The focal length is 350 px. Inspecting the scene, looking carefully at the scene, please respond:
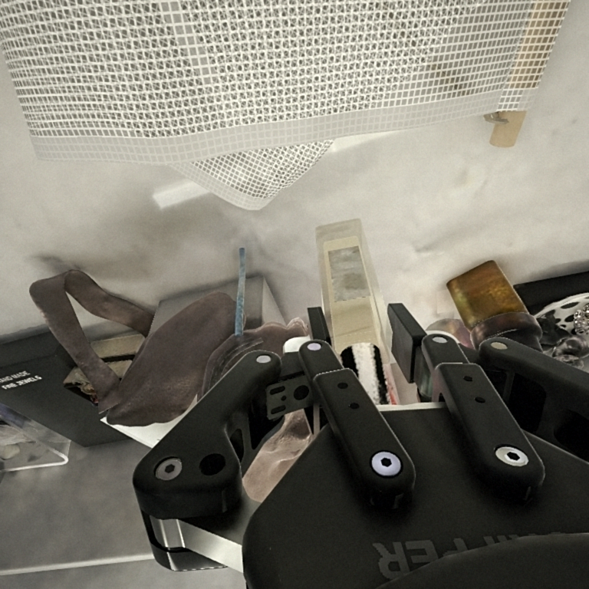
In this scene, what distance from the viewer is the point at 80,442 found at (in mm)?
426

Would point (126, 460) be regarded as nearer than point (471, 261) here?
No

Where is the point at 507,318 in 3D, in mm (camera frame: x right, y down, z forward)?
(154, 18, 250)

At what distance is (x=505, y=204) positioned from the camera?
0.245 m

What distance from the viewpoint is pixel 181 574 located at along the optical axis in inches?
13.22

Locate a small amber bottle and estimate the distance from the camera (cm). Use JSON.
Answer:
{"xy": [483, 297], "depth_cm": 27.0}

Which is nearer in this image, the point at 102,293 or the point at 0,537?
the point at 102,293

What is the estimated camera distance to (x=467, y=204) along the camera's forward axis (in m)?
0.243

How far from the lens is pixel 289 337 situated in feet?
0.690

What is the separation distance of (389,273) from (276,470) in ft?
0.622

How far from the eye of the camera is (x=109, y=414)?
246 millimetres

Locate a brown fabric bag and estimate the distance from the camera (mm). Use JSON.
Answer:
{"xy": [178, 347], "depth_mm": 222}

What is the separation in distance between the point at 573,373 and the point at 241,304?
0.163 m

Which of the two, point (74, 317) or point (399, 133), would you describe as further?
point (74, 317)

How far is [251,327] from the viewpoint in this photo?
0.245 m

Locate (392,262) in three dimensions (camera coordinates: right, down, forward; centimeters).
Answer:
(7.9, -2.6, 28.0)

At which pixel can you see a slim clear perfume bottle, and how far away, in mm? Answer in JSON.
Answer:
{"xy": [360, 320], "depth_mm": 150}

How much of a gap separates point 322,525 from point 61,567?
46.6 cm

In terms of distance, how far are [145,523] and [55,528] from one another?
430 mm

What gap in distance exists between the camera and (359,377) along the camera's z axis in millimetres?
135
